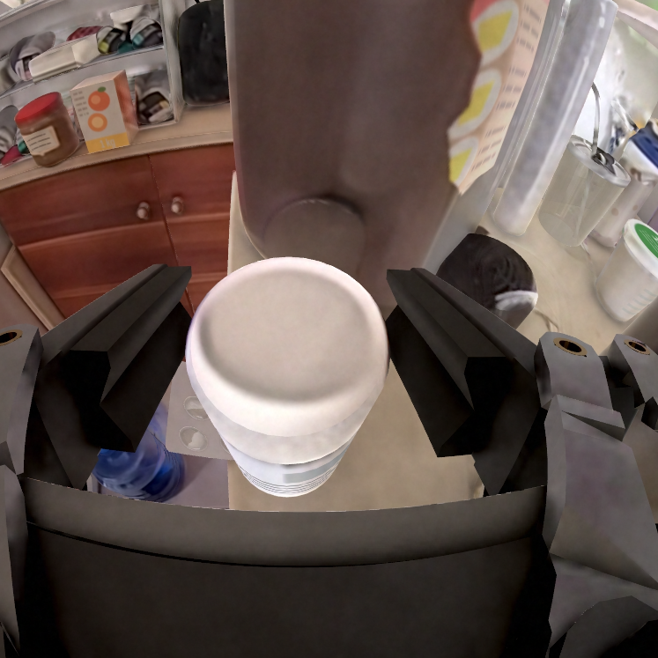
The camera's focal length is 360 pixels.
Prompt: am i left of the grey long tube at pixel (580, 64)
(Y/N)
Response: Y

Prompt: How far should the end effector advance along its axis to be level with the grey long tube at pixel (580, 64)? [millimetres] Leave out the unit.
Response: 157

Prompt: Vertically, in the tool's frame, how far is it from the tool tip's line to the grey long tube at pixel (580, 64)? [millimetres] Leave out the unit. Use signs: + is down.
Response: -180

